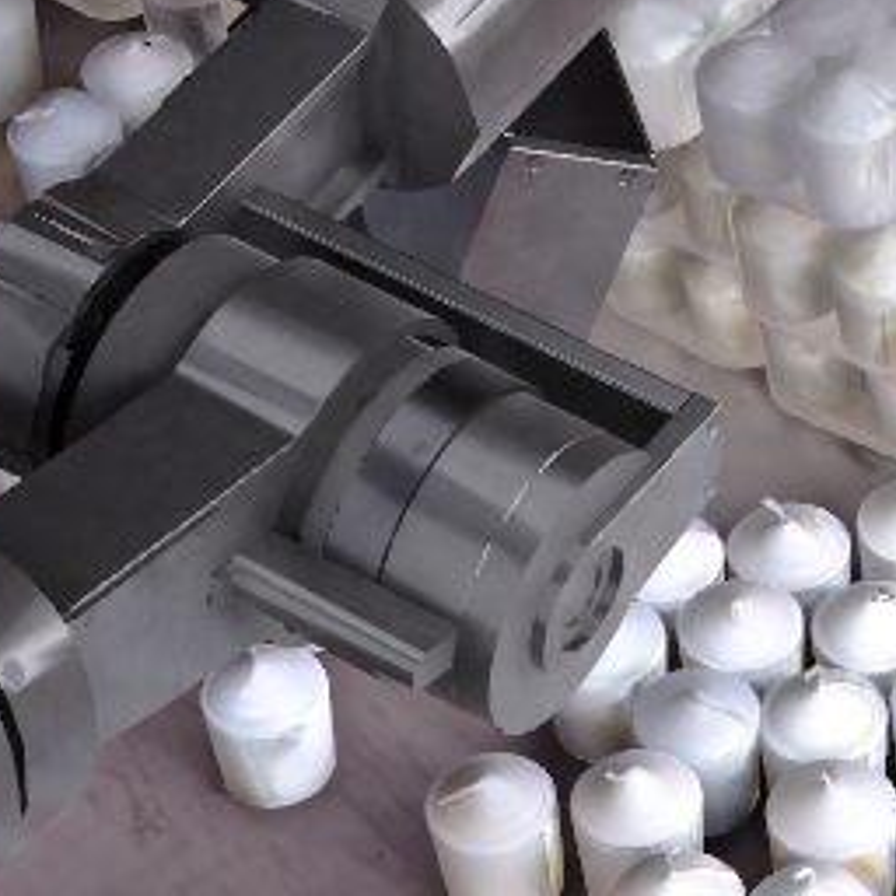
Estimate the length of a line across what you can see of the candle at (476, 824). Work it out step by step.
Real size: about 3.8 cm
Edge pixels: (427, 824), (560, 824)
Size in the image = 560 - 427 = 133 px
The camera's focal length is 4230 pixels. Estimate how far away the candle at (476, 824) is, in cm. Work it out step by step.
Distance = focal length * real size / size in the image = 4230 * 3.8 / 133 = 120.9 cm
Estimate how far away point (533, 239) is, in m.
1.14
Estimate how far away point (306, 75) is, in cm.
94.3
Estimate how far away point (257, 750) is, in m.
1.25
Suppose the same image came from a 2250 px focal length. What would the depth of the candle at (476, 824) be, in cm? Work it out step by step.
Distance = focal length * real size / size in the image = 2250 * 3.8 / 133 = 64.3 cm
